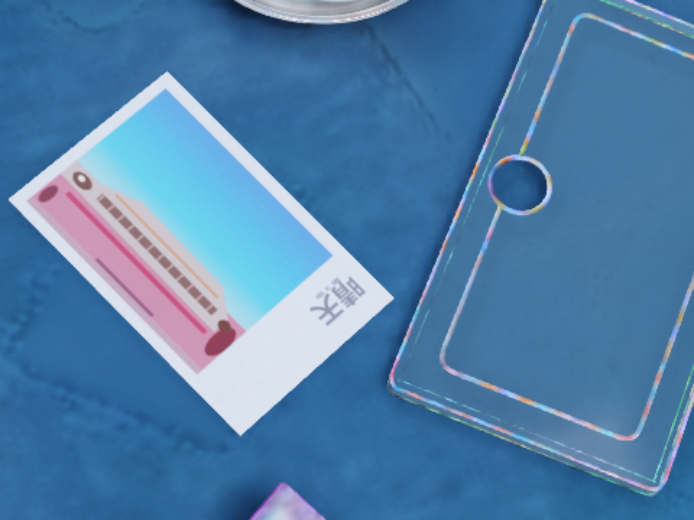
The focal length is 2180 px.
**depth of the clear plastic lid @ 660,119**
From the viewpoint of this photo, the clear plastic lid @ 660,119 is 93.3 centimetres away.

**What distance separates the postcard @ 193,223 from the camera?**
The z-distance from the camera to the postcard @ 193,223 is 90.2 centimetres.

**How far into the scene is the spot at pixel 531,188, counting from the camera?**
From the look of it, the spot at pixel 531,188 is 92.6 centimetres from the camera.

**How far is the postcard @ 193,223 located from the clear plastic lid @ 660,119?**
The vector from the postcard @ 193,223 to the clear plastic lid @ 660,119 has a length of 20.5 centimetres.

